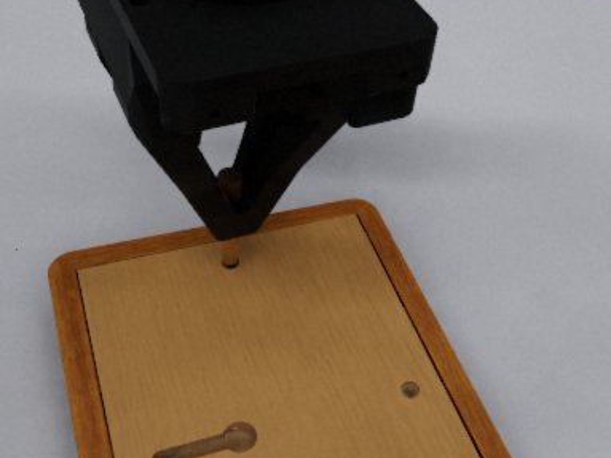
Distance, the spot at pixel (123, 58) to the spot at pixel (311, 61)? (in centimetres) -> 5.4 centimeters
Checking: how far is the spot at pixel (436, 174) from my camera right now? (in centimetres) -> 35.8 centimeters
Depth reading at the spot at pixel (552, 393)? (in centimetres) -> 28.3 centimeters
Report the depth value at the spot at pixel (359, 71). (in centimetres) -> 17.6 centimeters
